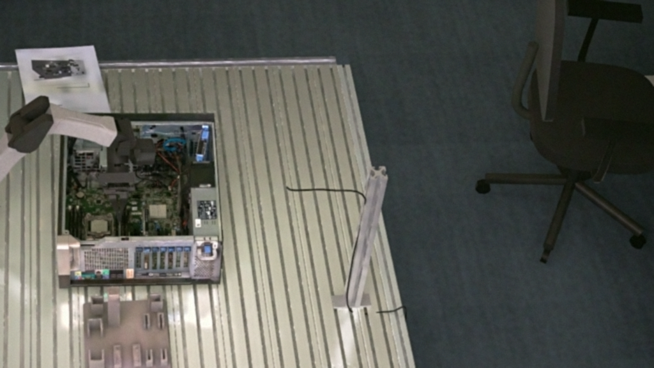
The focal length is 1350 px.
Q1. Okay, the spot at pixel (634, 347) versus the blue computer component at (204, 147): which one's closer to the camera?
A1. The blue computer component at (204, 147)

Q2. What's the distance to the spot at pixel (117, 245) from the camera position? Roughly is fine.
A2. Around 3.4 m

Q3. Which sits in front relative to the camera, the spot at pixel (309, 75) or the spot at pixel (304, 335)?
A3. The spot at pixel (304, 335)

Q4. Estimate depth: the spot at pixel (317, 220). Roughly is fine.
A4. Around 3.7 m

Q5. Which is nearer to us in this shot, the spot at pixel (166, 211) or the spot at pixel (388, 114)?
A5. The spot at pixel (166, 211)

